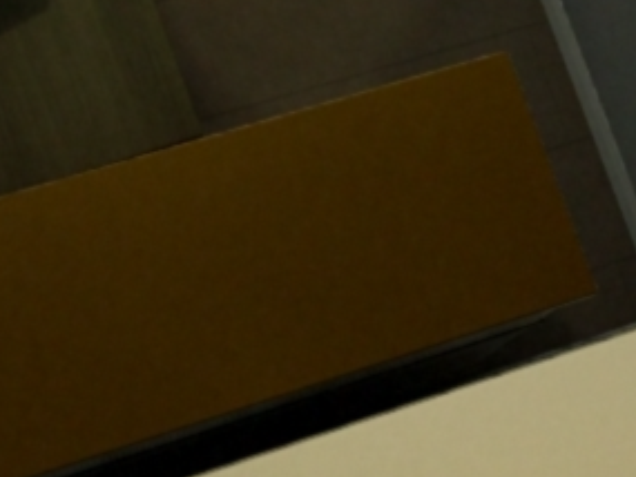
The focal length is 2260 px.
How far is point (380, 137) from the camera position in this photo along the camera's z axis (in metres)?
4.385

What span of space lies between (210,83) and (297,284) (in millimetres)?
1085

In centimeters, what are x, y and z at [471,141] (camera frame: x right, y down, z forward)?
(30.2, -19.0, 441.9)

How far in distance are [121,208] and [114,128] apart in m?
0.213

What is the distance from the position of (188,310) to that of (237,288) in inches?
4.06

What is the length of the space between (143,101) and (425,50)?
113.9cm

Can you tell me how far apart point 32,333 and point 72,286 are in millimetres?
115

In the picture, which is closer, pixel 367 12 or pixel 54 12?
pixel 54 12

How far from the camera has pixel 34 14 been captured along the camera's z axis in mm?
4425

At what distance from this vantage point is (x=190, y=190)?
4.287 metres

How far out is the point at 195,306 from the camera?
4.237 m

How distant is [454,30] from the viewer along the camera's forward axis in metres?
5.398

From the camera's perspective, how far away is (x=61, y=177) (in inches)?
171.41

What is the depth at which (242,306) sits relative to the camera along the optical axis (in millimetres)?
4254

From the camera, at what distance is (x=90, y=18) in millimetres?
4442

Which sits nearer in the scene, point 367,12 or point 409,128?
point 409,128

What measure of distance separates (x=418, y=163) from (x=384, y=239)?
0.169 metres

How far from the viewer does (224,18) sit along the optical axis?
5294 millimetres

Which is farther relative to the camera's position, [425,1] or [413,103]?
[425,1]

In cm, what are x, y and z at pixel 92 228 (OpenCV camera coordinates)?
(-42.1, -1.9, 423.5)

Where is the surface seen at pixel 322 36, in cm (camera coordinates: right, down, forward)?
(1.0, -47.7, 533.0)
